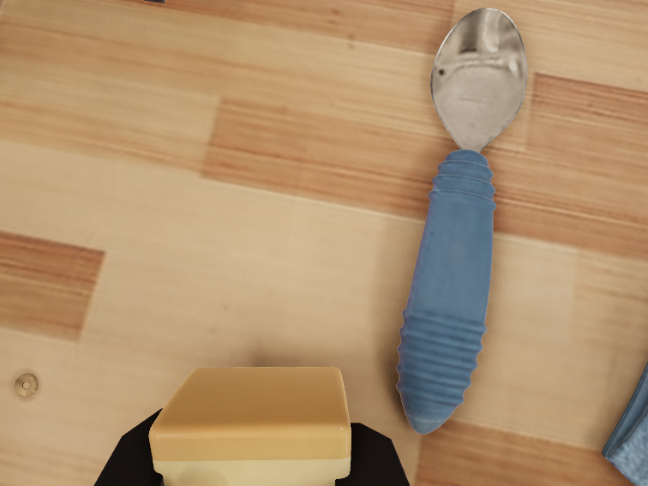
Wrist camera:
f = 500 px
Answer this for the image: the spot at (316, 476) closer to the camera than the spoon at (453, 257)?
yes

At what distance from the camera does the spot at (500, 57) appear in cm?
~17.0 cm

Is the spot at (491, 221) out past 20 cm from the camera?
no

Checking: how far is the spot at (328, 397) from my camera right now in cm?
~10.1 cm

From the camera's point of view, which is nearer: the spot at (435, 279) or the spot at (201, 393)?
the spot at (201, 393)

